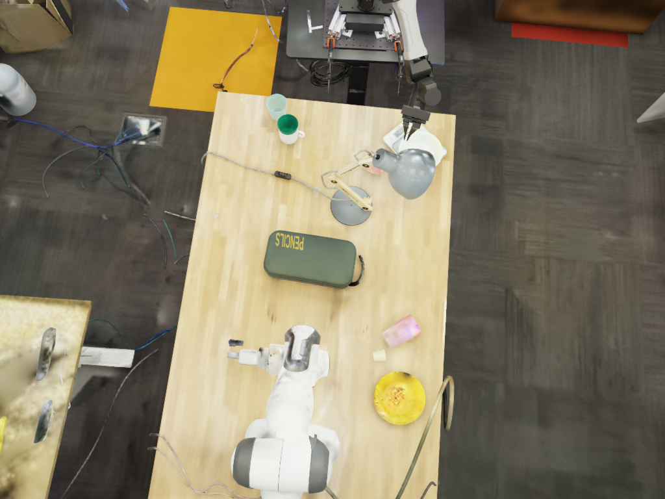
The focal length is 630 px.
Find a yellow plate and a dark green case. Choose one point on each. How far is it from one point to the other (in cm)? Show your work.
Yellow plate: at (409, 398), depth ≈ 205.9 cm
Dark green case: at (284, 260), depth ≈ 211.1 cm
Difference in the image plane ≈ 61.5 cm
Depth difference = 211.1 - 205.9 = 5.2 cm
Straight-line distance = √(difference in the image plane² + depth difference²) = √(61.5² + 5.2²) = 61.7 cm
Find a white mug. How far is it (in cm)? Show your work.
Location: (284, 127)
Edge pixels: (282, 115), (295, 141)
Size in pixels = √((295 - 282)² + (141 - 115)²) = 29 px
True size ≈ 11.0 cm
Distance = focal length · true size / size in pixels = 630 · 11.0 / 29 = 239.0 cm
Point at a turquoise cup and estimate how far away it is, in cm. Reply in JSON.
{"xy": [280, 101], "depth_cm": 231.7}
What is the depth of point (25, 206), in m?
2.982
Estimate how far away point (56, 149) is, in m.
3.069
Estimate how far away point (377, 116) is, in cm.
235.6
